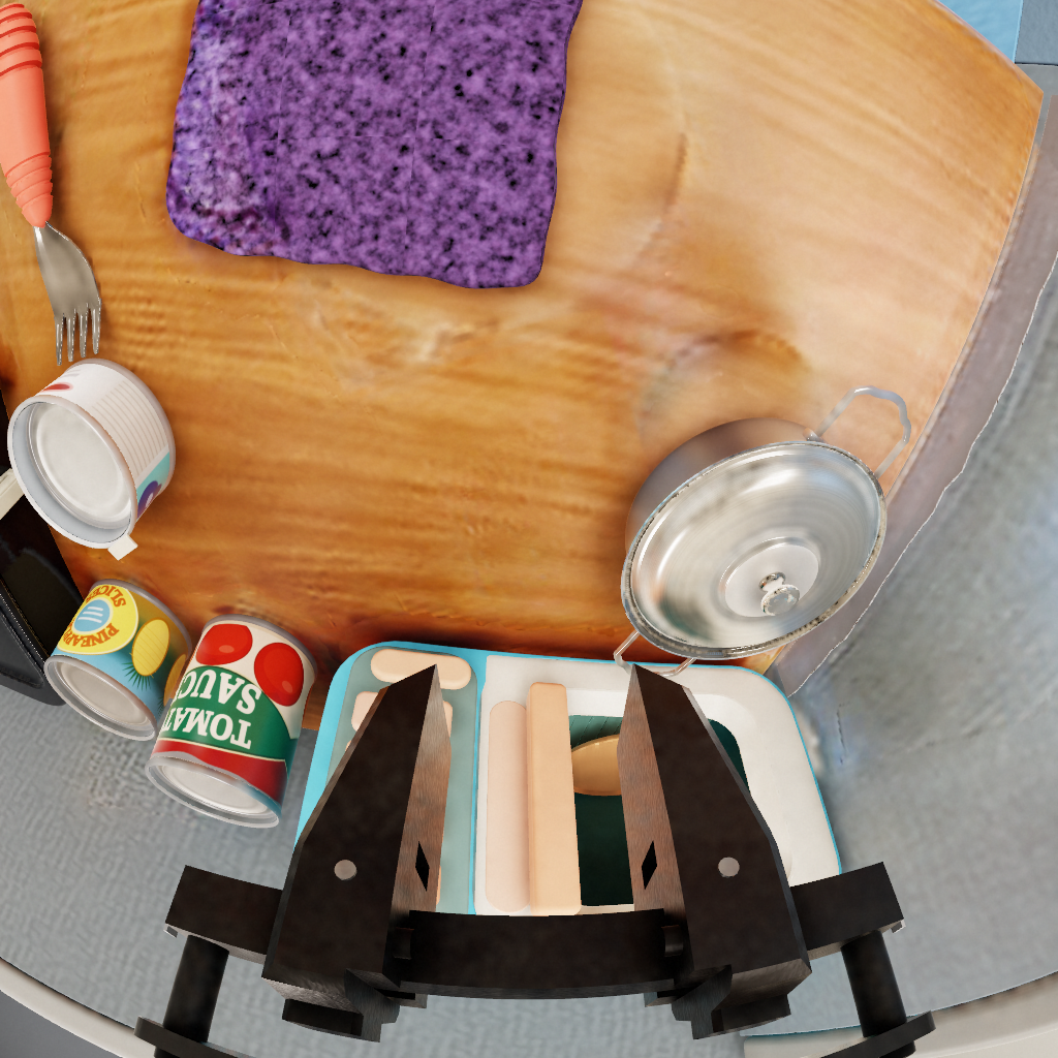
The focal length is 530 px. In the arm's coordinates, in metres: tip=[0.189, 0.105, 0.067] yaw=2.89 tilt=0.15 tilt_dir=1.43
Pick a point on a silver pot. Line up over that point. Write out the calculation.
Silver pot: pixel (761, 433)
Where the gripper would land: (526, 427)
Offset right in the image ≈ 0.075 m
Offset up in the image ≈ 0.007 m
Image right, in the arm's axes = (cos(yaw), sin(yaw)) = (cos(2.89), sin(2.89)) = (-0.969, 0.249)
Image up, in the arm's axes = (-sin(yaw), cos(yaw)) = (-0.249, -0.969)
Move = offset right × image right + offset up × image up = 0.075 × (-0.969, 0.249) + 0.007 × (-0.249, -0.969) = (-0.074, 0.012) m
Goal = tip + move = (0.189, 0.105) + (-0.074, 0.012) = (0.115, 0.117) m
Distance to move = √((-0.074)² + 0.012²) = 0.075 m
Lined up before moving (within 0.02 m)? 0.075 ≥ 0.02, so no
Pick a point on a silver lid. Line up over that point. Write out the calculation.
Silver lid: pixel (778, 555)
Where the gripper would land: (526, 427)
Offset right in the image ≈ 0.079 m
Offset up in the image ≈ -0.023 m
Image right, in the arm's axes = (cos(yaw), sin(yaw)) = (cos(2.89), sin(2.89)) = (-0.969, 0.249)
Image up, in the arm's axes = (-sin(yaw), cos(yaw)) = (-0.249, -0.969)
Move = offset right × image right + offset up × image up = 0.079 × (-0.969, 0.249) + (-0.023) × (-0.249, -0.969) = (-0.071, 0.042) m
Goal = tip + move = (0.189, 0.105) + (-0.071, 0.042) = (0.118, 0.147) m
Distance to move = √((-0.071)² + 0.042²) = 0.082 m
Lined up before moving (within 0.02 m)? 0.082 ≥ 0.02, so no
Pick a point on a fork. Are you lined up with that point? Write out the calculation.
Fork: pixel (75, 276)
Where the gripper would land: (526, 427)
Offset right in the image ≈ -0.155 m
Offset up in the image ≈ 0.075 m
Image right, in the arm's axes = (cos(yaw), sin(yaw)) = (cos(2.89), sin(2.89)) = (-0.969, 0.249)
Image up, in the arm's axes = (-sin(yaw), cos(yaw)) = (-0.249, -0.969)
Move = offset right × image right + offset up × image up = -0.155 × (-0.969, 0.249) + 0.075 × (-0.249, -0.969) = (0.132, -0.111) m
Goal = tip + move = (0.189, 0.105) + (0.132, -0.111) = (0.321, -0.006) m
Distance to move = √(0.132² + (-0.111)²) = 0.172 m
Lined up (within 0.02 m)? 0.172 ≥ 0.02, so no
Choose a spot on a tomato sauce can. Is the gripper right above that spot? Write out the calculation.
Tomato sauce can: pixel (237, 681)
Where the gripper would land: (526, 427)
Offset right in the image ≈ -0.128 m
Offset up in the image ≈ -0.096 m
Image right, in the arm's axes = (cos(yaw), sin(yaw)) = (cos(2.89), sin(2.89)) = (-0.969, 0.249)
Image up, in the arm's axes = (-sin(yaw), cos(yaw)) = (-0.249, -0.969)
Move = offset right × image right + offset up × image up = -0.128 × (-0.969, 0.249) + (-0.096) × (-0.249, -0.969) = (0.148, 0.061) m
Goal = tip + move = (0.189, 0.105) + (0.148, 0.061) = (0.337, 0.166) m
Distance to move = √(0.148² + 0.061²) = 0.160 m
Lined up (within 0.02 m)? 0.160 ≥ 0.02, so no
